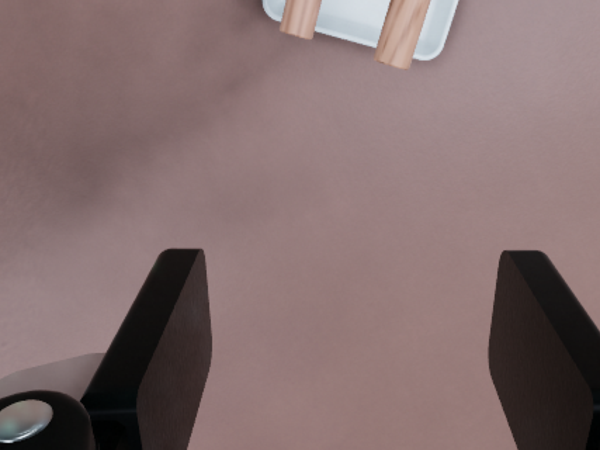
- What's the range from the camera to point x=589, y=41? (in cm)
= 34.0
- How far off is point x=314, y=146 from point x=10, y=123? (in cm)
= 19.0
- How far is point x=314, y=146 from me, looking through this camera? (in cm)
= 36.9
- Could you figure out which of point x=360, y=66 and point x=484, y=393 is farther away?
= point x=484, y=393
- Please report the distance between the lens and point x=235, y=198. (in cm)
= 38.4
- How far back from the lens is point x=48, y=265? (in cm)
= 40.6
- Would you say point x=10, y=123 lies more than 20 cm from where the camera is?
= Yes.
